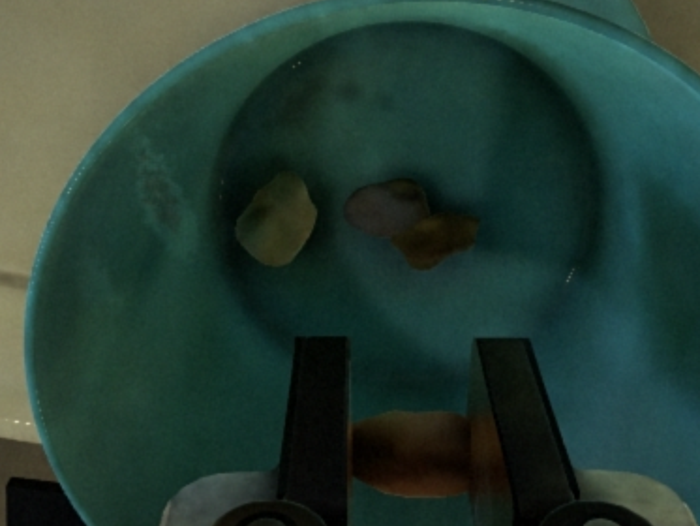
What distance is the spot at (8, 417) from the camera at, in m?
The camera is 0.202 meters from the spot at (8, 417).
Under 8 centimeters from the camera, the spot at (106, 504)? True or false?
false
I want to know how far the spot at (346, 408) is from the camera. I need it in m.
0.116 meters or so.
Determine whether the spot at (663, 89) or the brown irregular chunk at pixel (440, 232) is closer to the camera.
The spot at (663, 89) is closer to the camera.
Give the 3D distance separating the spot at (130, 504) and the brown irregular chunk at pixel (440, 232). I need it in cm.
6.7 centimeters
